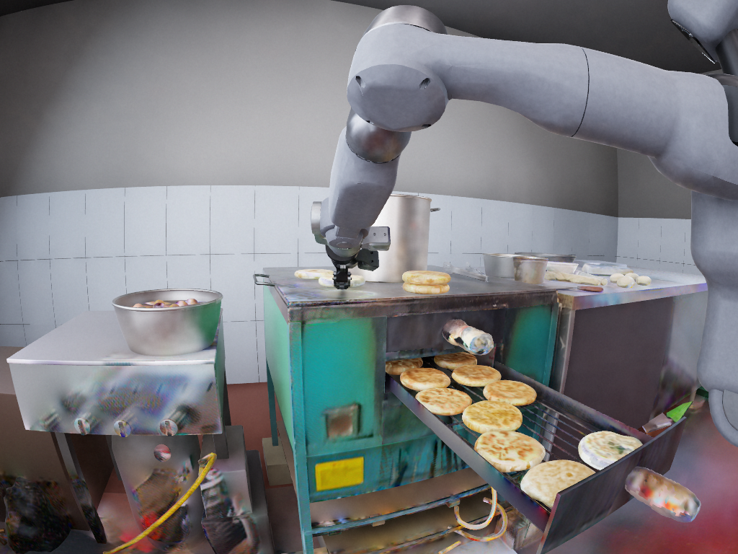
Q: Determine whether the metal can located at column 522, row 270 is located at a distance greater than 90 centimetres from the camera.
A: yes
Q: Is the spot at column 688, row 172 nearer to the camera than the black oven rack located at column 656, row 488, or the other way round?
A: That's the spot at column 688, row 172.
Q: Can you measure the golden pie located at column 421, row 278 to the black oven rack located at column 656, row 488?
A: About 64.6 centimetres apart.
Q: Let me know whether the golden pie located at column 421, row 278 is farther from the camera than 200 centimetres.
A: no
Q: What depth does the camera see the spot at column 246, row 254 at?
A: It's roughly 237.4 centimetres from the lens.
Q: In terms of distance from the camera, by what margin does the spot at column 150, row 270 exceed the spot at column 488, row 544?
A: Roughly 112.7 centimetres.
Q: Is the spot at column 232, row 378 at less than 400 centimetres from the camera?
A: yes
